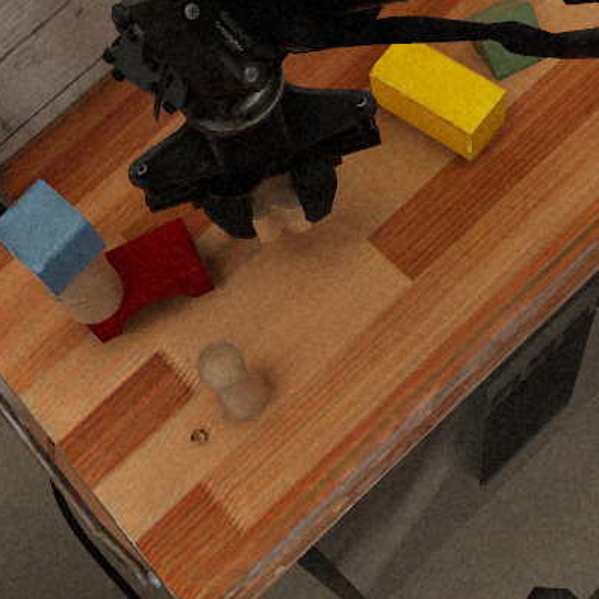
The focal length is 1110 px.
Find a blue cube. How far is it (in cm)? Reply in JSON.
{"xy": [62, 251], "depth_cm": 43.2}
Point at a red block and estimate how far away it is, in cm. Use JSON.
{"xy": [180, 268], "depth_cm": 51.2}
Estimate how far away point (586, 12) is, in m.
0.556
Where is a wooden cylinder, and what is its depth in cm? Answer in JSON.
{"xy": [93, 309], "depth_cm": 49.5}
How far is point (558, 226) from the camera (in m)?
0.512
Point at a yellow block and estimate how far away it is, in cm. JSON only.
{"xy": [471, 118], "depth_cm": 51.3}
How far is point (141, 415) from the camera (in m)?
0.517
